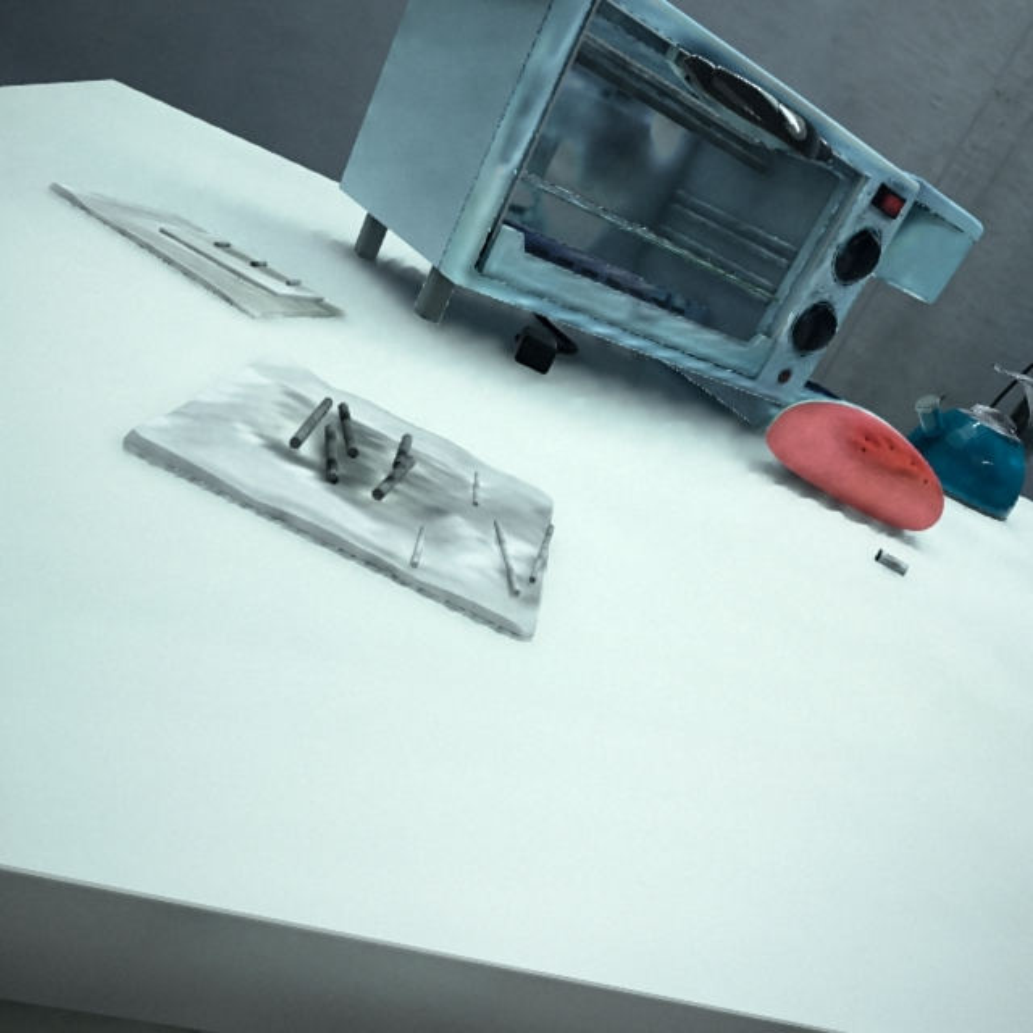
(1) Tell me how long the toy watermelon slice at (x=894, y=478) is, end to end. Use a full sentence.
Solution: The longest side of the toy watermelon slice at (x=894, y=478) is approximately 12.3 cm.
(2) Across, is the toy watermelon slice at (x=894, y=478) bigger than 2.4 cm?
Solution: Yes.
(3) What is the Euclidean distance between the small packet at (x=246, y=286) and the toy watermelon slice at (x=894, y=478)? Use a full sentence.
Solution: The small packet at (x=246, y=286) and the toy watermelon slice at (x=894, y=478) are 40.7 cm apart.
(4) Which is closer: the clear packet at (x=391, y=518), the small packet at (x=246, y=286)? Use a full sentence.
Solution: Measured from the camera, the closer of the clear packet at (x=391, y=518) and the small packet at (x=246, y=286) is the clear packet.
